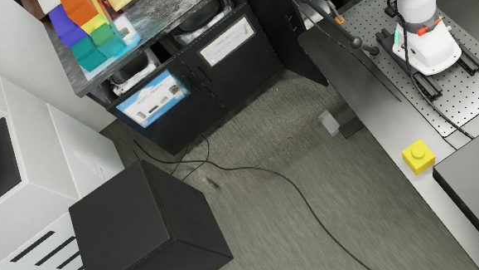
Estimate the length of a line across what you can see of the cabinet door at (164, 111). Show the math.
Actual size: about 39.0 cm
Edge pixels: (139, 132), (201, 82)
Size in pixels = sqrt((201 - 139)^2 + (132 - 82)^2) = 80 px
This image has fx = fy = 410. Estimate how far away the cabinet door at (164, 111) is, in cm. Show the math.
Depth = focal length * actual size / size in pixels = 410 * 39.0 / 80 = 199.9 cm
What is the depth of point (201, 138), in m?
2.44
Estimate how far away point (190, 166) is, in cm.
236.6
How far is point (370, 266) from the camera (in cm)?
186.4
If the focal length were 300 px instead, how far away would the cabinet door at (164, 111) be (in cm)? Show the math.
Depth = focal length * actual size / size in pixels = 300 * 39.0 / 80 = 146.2 cm
